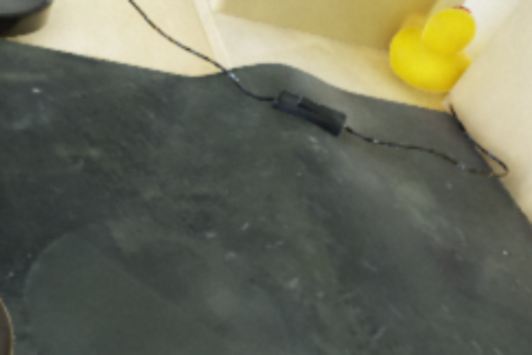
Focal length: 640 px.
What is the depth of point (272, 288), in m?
0.391
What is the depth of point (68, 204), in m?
0.395
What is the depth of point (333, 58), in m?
0.628
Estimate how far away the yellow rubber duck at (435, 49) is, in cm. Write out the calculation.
Actual span ≈ 6.4 cm
Endpoints: (424, 25), (453, 85)
Apparent span = sqrt((453 - 424)^2 + (85 - 25)^2) = 67 px
Depth = focal length * actual span / apparent span = 640 * 6.4 / 67 = 61.1 cm
